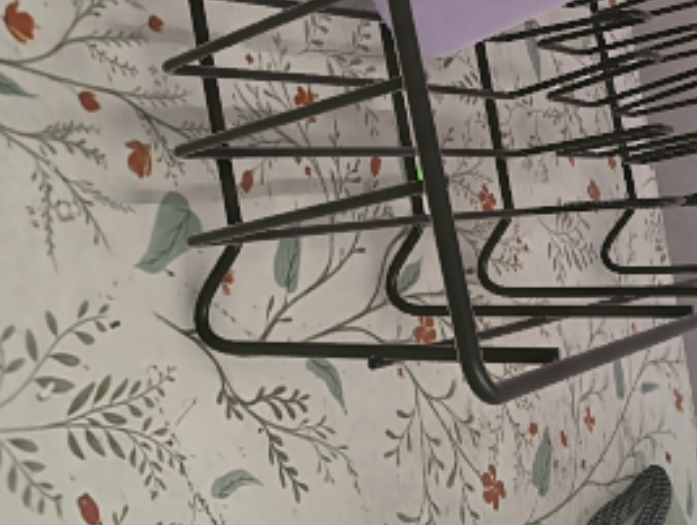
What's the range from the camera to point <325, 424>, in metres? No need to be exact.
About 0.46 m from the camera.

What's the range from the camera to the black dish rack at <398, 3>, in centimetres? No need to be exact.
The black dish rack at <398, 3> sits about 30 cm away.

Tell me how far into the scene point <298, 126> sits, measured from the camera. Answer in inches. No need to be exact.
Around 19 in.

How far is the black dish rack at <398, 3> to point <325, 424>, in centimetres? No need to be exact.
Estimated: 20 cm.

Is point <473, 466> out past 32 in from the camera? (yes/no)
No.

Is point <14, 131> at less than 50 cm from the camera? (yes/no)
Yes.

